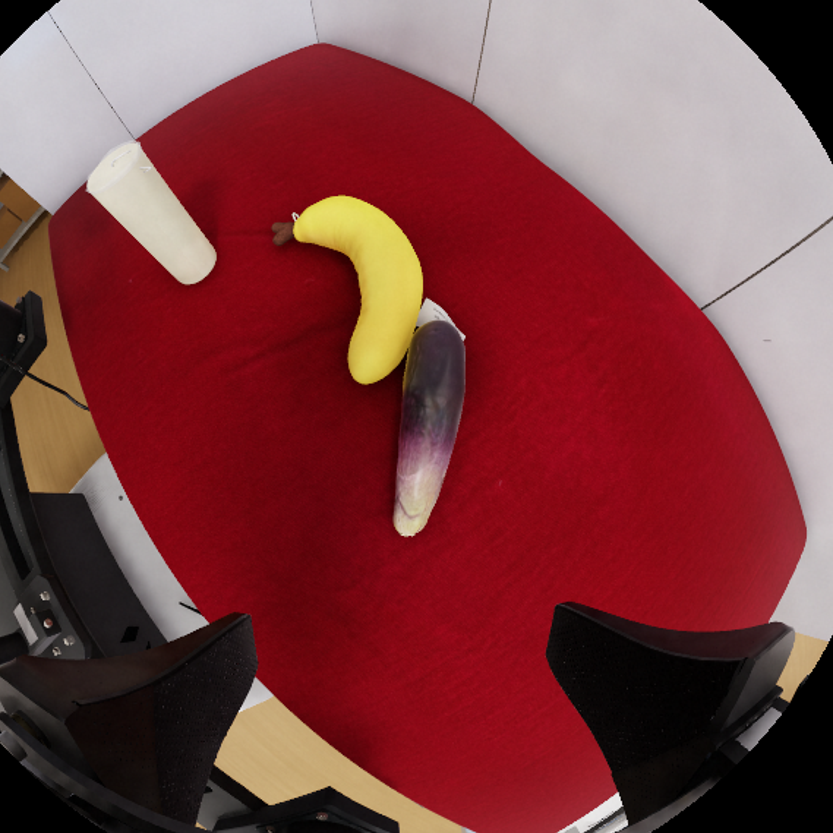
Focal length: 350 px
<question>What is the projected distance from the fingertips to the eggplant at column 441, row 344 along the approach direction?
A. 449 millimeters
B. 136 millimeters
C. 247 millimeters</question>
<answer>B.</answer>
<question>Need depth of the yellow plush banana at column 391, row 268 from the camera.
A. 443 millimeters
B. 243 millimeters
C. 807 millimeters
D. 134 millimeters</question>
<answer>B.</answer>
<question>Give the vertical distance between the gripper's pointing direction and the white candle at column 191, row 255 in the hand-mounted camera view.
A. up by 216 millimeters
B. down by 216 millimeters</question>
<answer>A.</answer>
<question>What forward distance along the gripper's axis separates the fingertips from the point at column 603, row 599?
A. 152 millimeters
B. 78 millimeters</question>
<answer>A.</answer>
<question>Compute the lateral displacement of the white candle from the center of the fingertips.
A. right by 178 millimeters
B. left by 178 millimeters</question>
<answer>B.</answer>
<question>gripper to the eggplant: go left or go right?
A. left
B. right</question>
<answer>B.</answer>
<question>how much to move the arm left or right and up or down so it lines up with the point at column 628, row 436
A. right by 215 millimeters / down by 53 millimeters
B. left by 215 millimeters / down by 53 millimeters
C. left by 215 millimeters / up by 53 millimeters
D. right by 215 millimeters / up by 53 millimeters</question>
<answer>D.</answer>
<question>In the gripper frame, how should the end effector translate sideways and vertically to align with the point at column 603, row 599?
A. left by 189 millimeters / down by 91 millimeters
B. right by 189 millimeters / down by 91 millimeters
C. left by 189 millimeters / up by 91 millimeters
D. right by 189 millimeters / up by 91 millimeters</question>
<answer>B.</answer>
